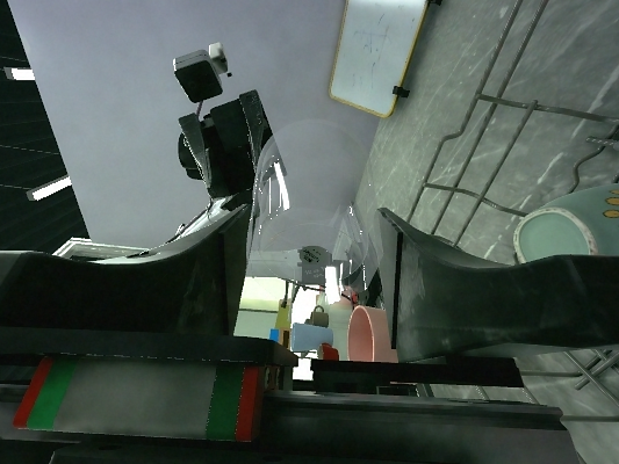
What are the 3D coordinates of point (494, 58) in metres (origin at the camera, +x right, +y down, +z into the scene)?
(0.151, -0.142, 0.214)

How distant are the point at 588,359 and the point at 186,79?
1.466 ft

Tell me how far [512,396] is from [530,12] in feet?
1.301

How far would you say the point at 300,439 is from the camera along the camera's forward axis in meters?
0.034

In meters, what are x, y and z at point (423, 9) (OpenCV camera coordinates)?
(0.201, -0.393, 0.463)

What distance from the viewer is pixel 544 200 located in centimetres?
24.3

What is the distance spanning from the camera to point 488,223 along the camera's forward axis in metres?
0.303

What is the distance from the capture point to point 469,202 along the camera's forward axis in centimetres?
33.6

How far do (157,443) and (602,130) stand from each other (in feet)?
1.050

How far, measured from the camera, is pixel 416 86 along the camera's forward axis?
0.515 m

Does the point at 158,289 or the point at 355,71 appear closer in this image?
the point at 158,289

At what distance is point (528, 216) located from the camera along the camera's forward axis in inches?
6.66

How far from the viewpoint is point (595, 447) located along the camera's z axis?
0.186m

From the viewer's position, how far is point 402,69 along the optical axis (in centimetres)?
51.8

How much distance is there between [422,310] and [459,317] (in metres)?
0.025

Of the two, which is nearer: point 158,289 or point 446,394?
point 158,289

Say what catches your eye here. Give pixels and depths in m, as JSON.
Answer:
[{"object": "clear glass cup", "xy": [294, 236], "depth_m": 0.121}, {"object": "whiteboard", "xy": [372, 70], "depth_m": 0.572}]

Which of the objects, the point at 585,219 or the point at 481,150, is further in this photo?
the point at 481,150
